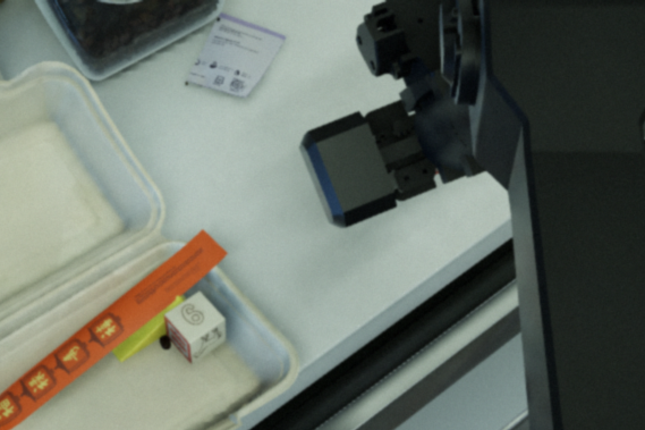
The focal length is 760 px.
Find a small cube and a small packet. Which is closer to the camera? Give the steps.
Small cube: at (183, 325), depth ≈ 50.7 cm
Small packet: at (220, 65), depth ≈ 65.6 cm
Comparison: 50.7 < 65.6
Answer: small cube
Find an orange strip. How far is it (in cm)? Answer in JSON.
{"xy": [122, 317], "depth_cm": 52.0}
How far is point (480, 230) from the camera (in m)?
0.556
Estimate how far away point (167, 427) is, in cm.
49.4
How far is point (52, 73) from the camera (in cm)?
57.0
